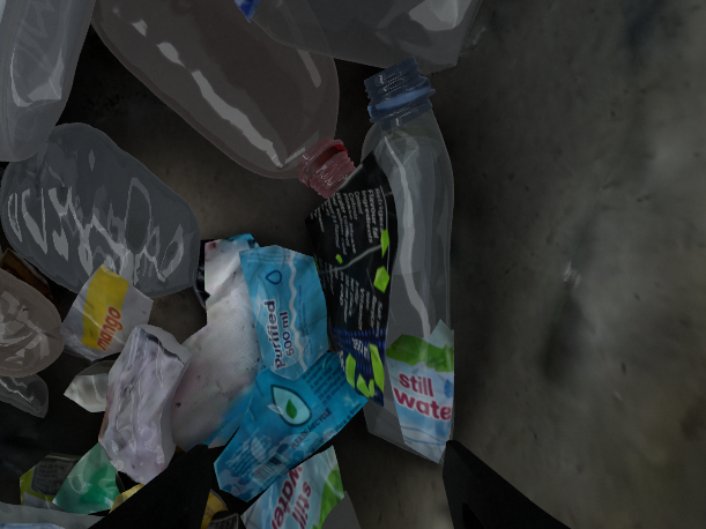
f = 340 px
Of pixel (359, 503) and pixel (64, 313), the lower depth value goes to pixel (359, 503).
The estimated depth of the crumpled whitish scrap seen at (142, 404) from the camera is 18.7 centimeters.
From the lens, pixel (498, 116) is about 19.0 centimeters away.
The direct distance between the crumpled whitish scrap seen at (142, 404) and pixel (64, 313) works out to 12.3 centimeters.
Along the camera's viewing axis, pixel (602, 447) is 13.1 centimeters out.
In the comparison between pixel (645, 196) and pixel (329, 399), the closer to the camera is pixel (645, 196).
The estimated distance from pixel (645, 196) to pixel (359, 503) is 20.9 centimeters.
